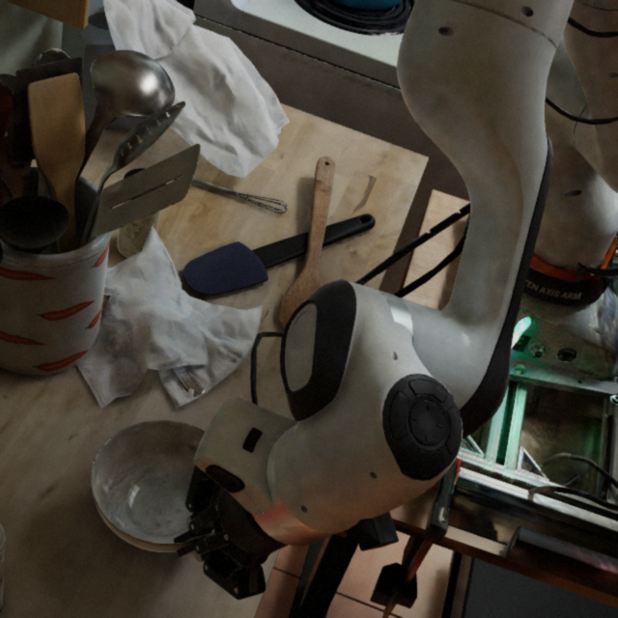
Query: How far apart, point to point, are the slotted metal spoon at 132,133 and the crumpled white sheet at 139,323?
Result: 8.4 in
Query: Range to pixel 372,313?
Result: 30.6 in
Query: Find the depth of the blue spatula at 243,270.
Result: 51.7 in
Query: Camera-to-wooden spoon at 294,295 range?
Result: 51.0 in
